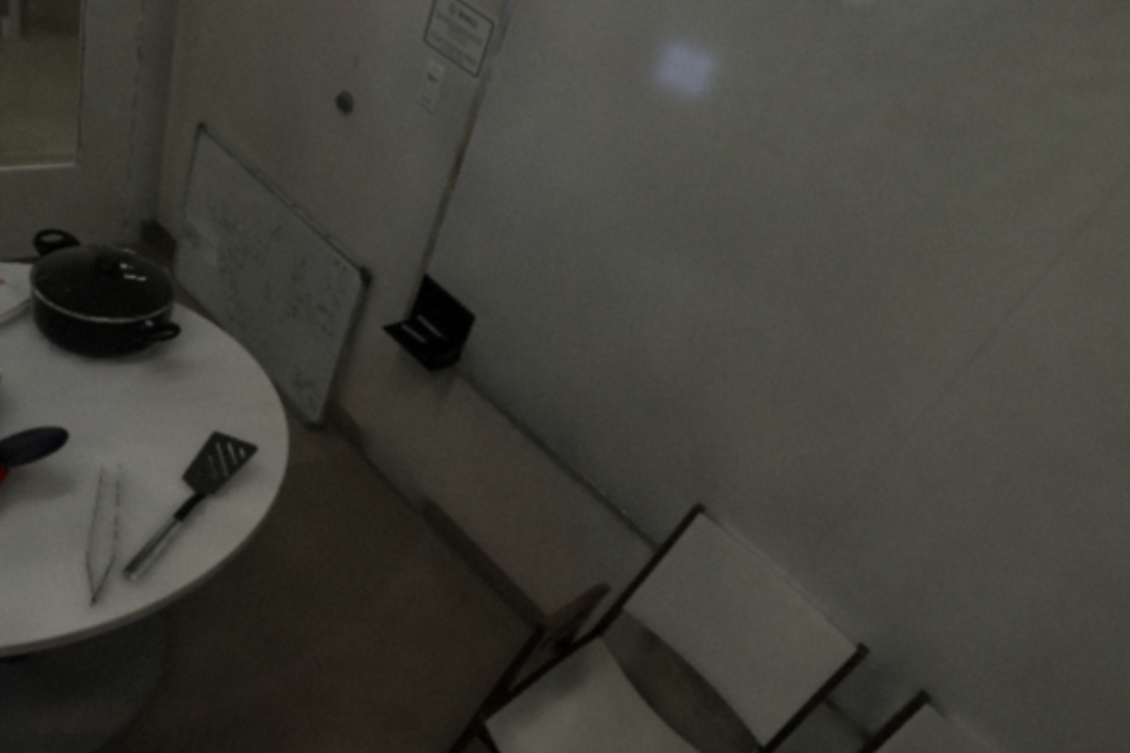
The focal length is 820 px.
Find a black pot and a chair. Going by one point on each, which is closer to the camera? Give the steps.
Black pot: at (127, 340), depth ≈ 152.7 cm
Chair: at (610, 736), depth ≈ 175.1 cm
Depths: 152.7 < 175.1
Closer: black pot
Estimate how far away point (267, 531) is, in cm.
229.1
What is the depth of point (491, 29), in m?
1.89
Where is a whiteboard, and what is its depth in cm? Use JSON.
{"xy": [276, 301], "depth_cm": 266.7}
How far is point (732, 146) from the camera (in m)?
1.59
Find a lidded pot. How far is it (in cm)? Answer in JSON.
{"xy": [110, 297], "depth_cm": 150.5}
